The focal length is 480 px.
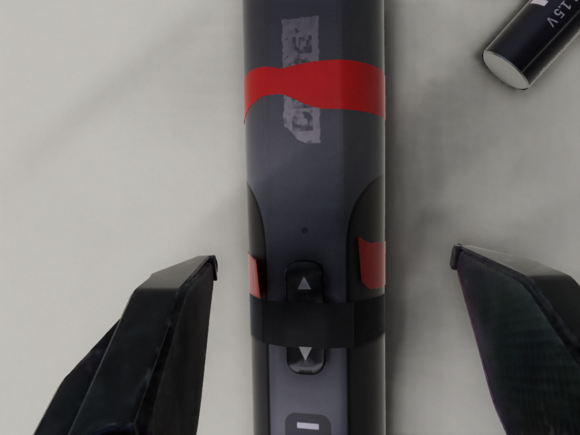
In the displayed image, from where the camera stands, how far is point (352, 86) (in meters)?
0.102

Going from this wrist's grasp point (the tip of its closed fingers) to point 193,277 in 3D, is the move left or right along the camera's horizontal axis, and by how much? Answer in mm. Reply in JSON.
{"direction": "left", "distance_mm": 27}

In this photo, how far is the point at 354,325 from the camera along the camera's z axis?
0.344 feet

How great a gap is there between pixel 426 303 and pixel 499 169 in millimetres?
41

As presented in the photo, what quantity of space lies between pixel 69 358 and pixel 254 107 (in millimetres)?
106

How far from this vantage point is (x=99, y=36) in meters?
0.148

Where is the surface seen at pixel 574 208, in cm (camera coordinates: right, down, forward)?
(7.3, -0.2, 12.4)

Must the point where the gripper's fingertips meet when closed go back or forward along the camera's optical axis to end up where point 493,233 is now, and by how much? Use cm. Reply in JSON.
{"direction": "forward", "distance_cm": 2.3}

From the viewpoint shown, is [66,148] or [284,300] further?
[66,148]

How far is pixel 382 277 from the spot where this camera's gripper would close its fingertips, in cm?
1.5

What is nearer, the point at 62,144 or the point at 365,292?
the point at 365,292

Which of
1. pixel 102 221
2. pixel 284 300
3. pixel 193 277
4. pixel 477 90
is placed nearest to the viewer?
pixel 193 277

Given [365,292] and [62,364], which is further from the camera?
[62,364]

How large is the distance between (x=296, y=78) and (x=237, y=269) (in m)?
0.063

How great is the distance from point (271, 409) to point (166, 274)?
0.146 feet

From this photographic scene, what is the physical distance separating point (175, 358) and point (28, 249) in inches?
4.47

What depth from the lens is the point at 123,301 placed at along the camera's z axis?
15.1cm

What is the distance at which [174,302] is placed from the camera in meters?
0.072

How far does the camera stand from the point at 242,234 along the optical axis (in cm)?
14.2

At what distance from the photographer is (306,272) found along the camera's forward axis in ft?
0.337

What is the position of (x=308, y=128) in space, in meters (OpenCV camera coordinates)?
(0.004, -0.019, 0.103)

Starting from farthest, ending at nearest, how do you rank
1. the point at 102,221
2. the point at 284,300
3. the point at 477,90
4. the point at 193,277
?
1. the point at 102,221
2. the point at 477,90
3. the point at 284,300
4. the point at 193,277

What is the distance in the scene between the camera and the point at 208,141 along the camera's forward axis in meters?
0.143

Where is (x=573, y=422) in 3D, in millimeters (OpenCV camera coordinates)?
(36, 26, 61)

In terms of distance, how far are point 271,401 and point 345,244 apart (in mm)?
40

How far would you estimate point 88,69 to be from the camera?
0.490ft

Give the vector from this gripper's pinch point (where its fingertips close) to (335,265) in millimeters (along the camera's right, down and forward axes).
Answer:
(0, 1, -2)
